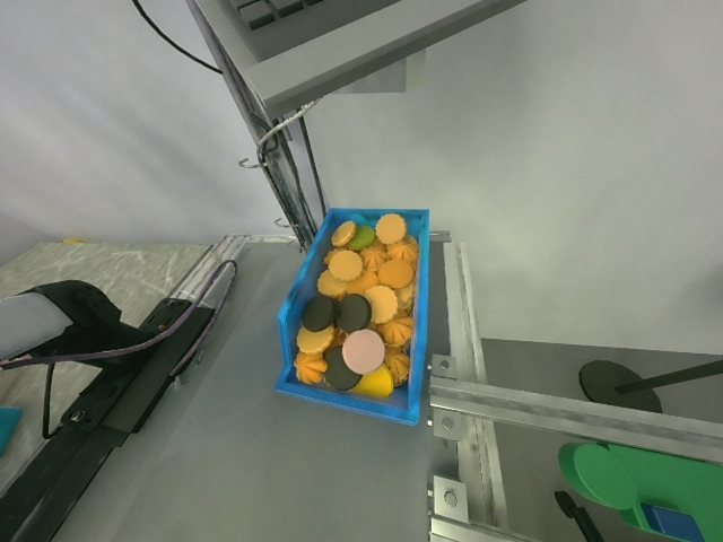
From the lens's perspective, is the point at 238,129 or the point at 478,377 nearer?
the point at 478,377

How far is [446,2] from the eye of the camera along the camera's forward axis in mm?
81

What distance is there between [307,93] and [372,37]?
1.27 inches

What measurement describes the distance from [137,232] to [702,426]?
1078mm

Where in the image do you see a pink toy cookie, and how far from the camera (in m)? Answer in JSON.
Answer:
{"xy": [368, 357], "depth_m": 0.219}

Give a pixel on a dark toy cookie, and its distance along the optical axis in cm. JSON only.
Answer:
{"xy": [351, 306], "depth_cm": 24.1}

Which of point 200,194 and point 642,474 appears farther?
point 200,194

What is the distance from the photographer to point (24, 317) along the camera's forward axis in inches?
8.64

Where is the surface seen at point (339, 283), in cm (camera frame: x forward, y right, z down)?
(27.9, -2.9, 1.7)

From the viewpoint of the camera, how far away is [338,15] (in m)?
0.10

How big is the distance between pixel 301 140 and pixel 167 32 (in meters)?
0.18

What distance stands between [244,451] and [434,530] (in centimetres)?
21.5

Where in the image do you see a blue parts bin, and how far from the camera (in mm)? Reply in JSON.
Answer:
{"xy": [416, 220], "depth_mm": 306}

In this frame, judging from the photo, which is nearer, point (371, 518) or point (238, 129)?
point (371, 518)

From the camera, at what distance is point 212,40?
20.1 centimetres

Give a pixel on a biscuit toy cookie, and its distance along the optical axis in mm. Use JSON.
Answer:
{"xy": [343, 233], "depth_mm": 307}

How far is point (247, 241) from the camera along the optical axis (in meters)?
0.51

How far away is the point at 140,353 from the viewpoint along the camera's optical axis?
32.6 centimetres

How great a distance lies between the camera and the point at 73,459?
0.895ft

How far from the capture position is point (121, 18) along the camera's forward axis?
0.848 ft

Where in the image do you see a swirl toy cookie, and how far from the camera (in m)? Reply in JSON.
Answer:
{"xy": [372, 261], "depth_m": 0.282}

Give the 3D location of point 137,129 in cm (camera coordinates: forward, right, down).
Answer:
(36.5, -38.9, -24.6)
